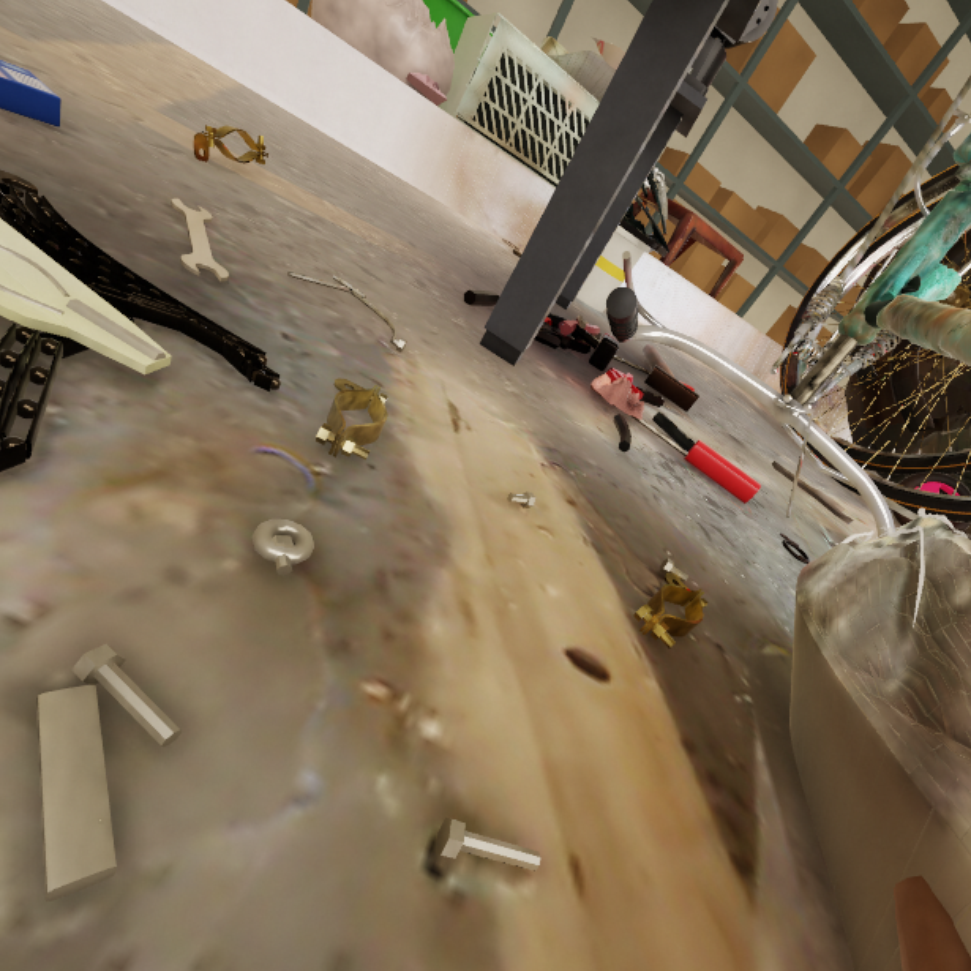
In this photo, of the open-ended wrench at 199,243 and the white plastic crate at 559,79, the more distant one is the white plastic crate.
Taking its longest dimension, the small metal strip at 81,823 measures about 40 millimetres.
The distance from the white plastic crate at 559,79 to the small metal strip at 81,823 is 1369 millimetres.
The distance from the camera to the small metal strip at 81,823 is 97 millimetres.
